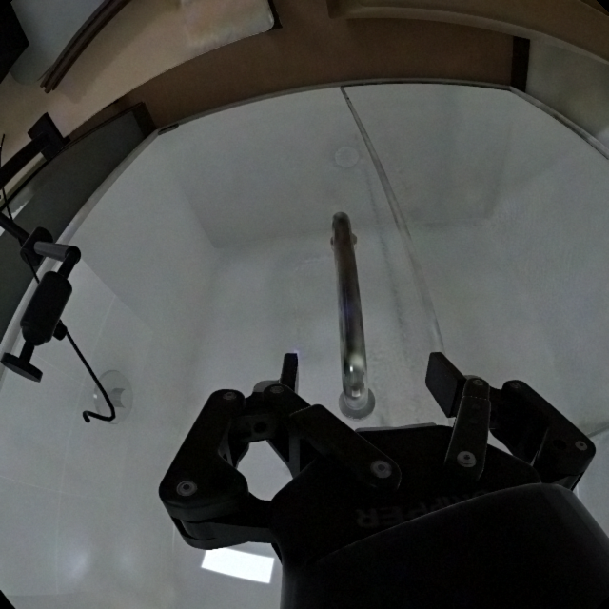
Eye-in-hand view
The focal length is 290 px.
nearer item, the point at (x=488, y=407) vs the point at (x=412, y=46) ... the point at (x=488, y=407)
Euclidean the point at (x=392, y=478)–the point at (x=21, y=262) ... 82 centimetres
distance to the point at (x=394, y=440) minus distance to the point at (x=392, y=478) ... 2 centimetres
